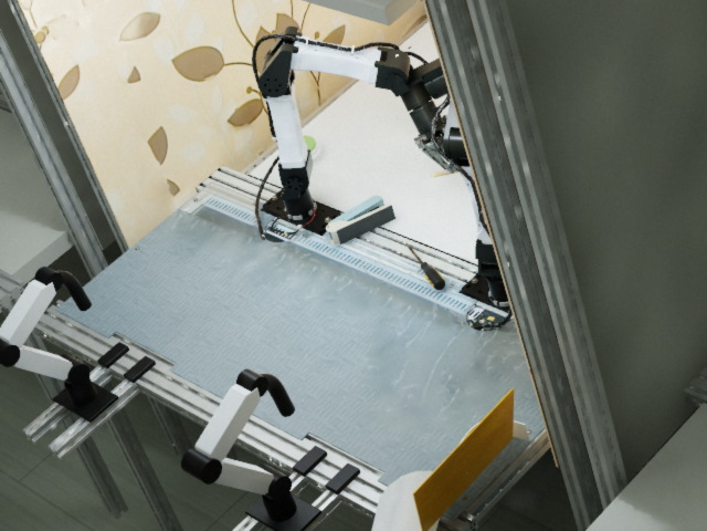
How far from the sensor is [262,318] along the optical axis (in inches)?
147.48

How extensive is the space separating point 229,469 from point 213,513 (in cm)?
135.0

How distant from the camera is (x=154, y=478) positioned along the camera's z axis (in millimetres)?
4283

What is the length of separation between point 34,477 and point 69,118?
124.2cm

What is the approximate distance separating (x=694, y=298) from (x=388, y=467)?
0.64 meters

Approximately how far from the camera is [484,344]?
3499mm

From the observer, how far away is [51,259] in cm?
419.0

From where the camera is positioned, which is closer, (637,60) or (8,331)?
(637,60)

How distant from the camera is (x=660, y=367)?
319.0 centimetres

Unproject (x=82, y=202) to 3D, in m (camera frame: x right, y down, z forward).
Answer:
(-0.626, -0.144, 4.133)

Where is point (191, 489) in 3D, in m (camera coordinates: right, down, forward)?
(-0.410, 0.567, 4.534)

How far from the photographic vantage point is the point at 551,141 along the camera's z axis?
2770mm

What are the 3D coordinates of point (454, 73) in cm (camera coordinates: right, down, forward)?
(15.5, -29.4, 274.2)

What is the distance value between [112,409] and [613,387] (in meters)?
1.12

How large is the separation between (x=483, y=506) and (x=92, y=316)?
1101mm

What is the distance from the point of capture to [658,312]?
3.13 meters

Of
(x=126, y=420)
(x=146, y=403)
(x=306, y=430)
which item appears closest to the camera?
(x=306, y=430)

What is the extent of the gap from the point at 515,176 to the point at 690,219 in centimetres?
52.4

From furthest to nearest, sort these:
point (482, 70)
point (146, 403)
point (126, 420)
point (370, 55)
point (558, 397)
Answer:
1. point (146, 403)
2. point (126, 420)
3. point (370, 55)
4. point (558, 397)
5. point (482, 70)

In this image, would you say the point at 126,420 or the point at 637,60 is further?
the point at 126,420

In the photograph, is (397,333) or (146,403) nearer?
(397,333)

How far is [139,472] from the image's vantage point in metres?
4.24

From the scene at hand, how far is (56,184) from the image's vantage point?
160.35 inches
